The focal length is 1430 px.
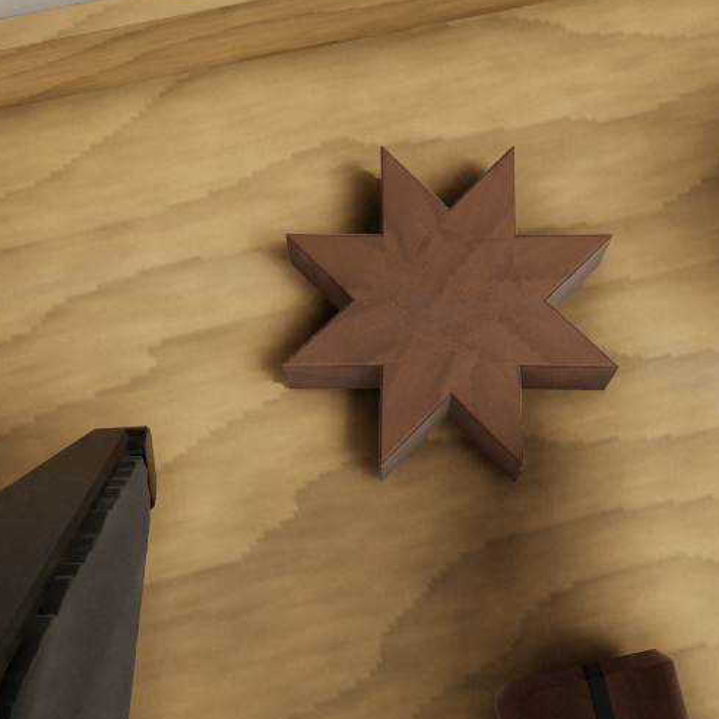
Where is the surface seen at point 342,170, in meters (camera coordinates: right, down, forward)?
(-0.001, -0.016, 0.120)

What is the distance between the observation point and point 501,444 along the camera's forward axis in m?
0.106

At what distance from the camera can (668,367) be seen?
0.379ft

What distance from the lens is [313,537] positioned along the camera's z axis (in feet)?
0.371

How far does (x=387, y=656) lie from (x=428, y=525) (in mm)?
10

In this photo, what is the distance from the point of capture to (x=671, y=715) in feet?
0.323

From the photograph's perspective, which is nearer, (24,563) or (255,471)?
(24,563)

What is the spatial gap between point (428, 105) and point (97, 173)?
29mm

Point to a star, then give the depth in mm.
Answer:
[444,347], 108 mm

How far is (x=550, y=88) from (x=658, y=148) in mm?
11

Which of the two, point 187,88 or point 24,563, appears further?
point 187,88

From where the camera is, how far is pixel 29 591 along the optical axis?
2.54 inches

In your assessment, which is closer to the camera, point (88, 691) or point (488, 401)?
point (88, 691)

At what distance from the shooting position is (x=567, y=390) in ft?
0.378

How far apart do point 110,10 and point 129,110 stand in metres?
0.011

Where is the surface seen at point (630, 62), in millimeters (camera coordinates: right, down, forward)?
(24, -26, 122)

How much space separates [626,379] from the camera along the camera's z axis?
0.115 meters

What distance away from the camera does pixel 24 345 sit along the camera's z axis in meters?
0.117
